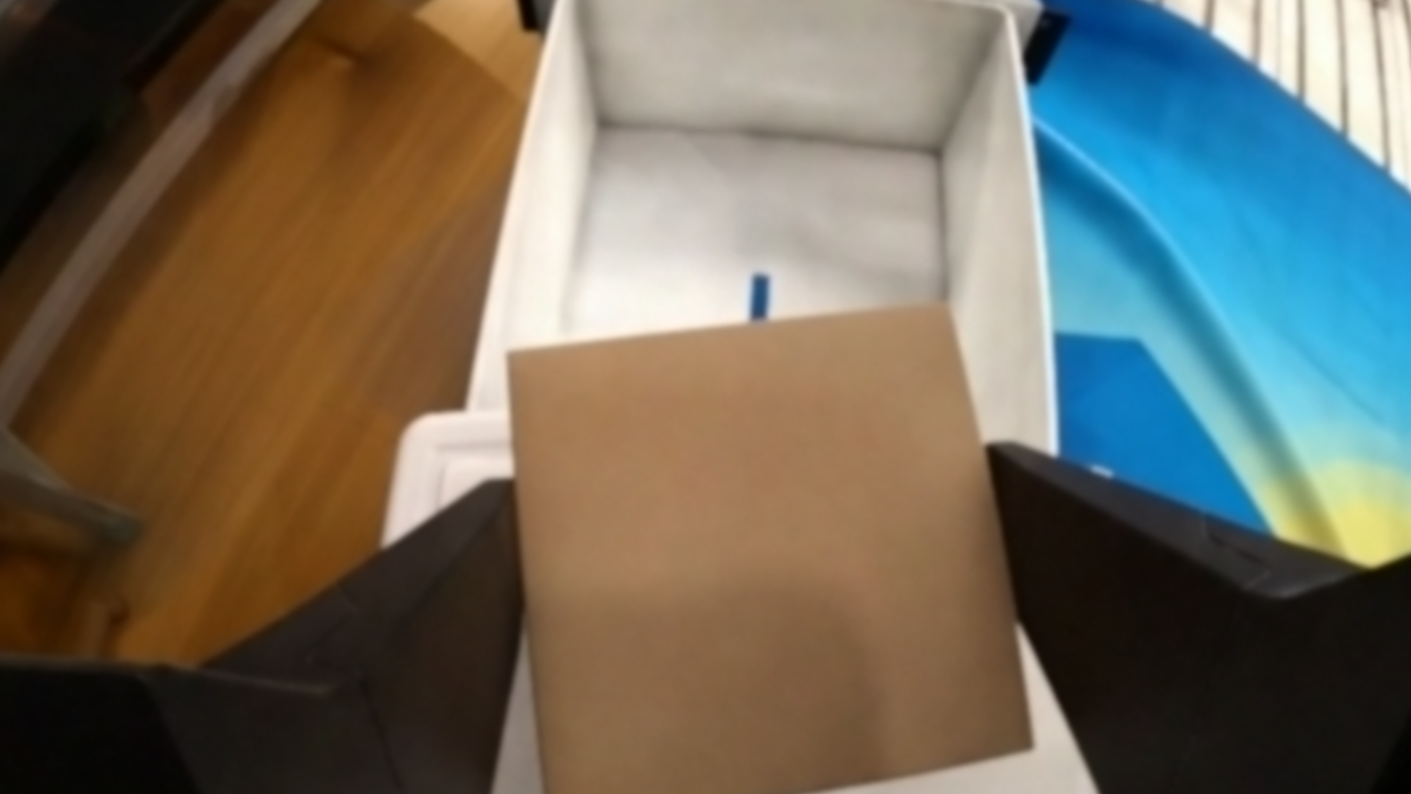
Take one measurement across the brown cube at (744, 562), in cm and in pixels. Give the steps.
Physical size ≈ 5.8 cm
Opposite edges: (523, 589), (999, 532)
Size in the image = √((999 − 523)² + (589 − 532)²) = 479 px
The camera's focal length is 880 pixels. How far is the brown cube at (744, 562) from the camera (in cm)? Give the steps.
Depth = focal length × physical size / size in the image = 880 × 5.8 / 479 = 10.7 cm
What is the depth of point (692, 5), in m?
0.268
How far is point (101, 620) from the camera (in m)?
1.027
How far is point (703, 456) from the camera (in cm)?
10.6
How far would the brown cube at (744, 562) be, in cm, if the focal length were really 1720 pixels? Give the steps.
Depth = focal length × physical size / size in the image = 1720 × 5.8 / 479 = 20.8 cm
